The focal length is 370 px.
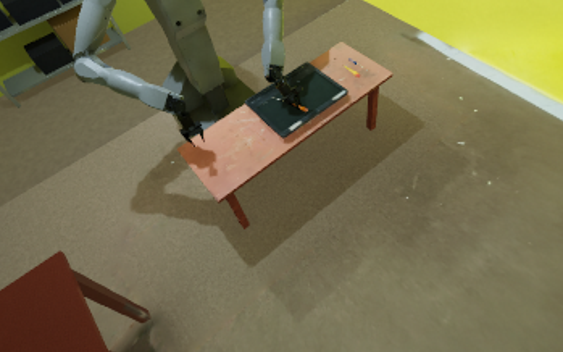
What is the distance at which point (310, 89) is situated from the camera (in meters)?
2.01

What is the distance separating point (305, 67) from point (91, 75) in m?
1.09

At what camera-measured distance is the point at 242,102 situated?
2.43 meters

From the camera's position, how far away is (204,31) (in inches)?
77.03

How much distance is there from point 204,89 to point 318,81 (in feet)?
2.25

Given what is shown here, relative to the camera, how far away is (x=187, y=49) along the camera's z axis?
196.6 centimetres

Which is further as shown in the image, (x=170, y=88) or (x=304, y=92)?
(x=170, y=88)

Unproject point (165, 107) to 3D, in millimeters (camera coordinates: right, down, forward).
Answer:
(-533, -321, 1717)

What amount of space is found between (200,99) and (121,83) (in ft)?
2.63

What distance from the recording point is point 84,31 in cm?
162.7

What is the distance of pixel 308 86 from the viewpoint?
79.72 inches

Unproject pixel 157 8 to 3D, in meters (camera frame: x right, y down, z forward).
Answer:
(-0.603, -0.818, 1.804)

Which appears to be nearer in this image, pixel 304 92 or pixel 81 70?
pixel 81 70

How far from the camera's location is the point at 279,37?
1.79 metres

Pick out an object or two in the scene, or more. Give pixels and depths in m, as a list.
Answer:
- black rectangular panel [289, 115]: 1.927 m

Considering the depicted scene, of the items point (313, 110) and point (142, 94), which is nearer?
point (142, 94)

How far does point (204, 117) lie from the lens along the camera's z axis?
240.6cm

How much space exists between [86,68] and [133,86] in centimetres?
21.5
